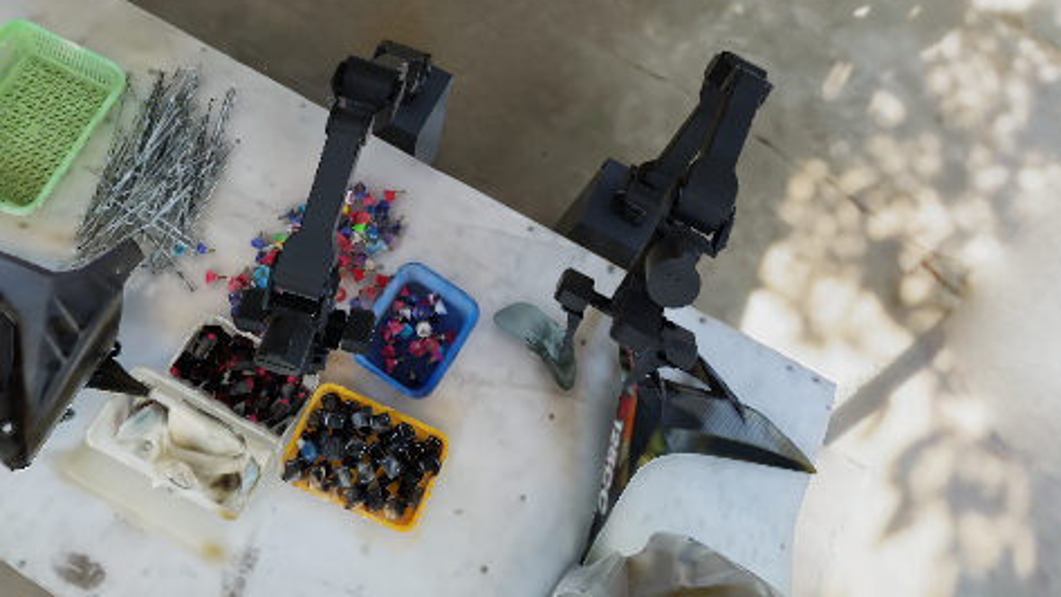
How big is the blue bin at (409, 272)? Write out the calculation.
Physical span ≈ 18.3 cm
Edges: (381, 381), (448, 280)
Span in pixels = √((448 - 381)² + (381 - 280)²) = 121 px
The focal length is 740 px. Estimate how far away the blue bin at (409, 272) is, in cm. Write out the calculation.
Distance = focal length · physical span / span in pixels = 740 · 18.3 / 121 = 111.9 cm
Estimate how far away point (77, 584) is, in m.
0.992
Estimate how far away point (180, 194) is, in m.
1.153
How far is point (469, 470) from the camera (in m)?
1.135
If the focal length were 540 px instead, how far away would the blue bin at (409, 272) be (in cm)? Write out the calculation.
Distance = focal length · physical span / span in pixels = 540 · 18.3 / 121 = 81.7 cm
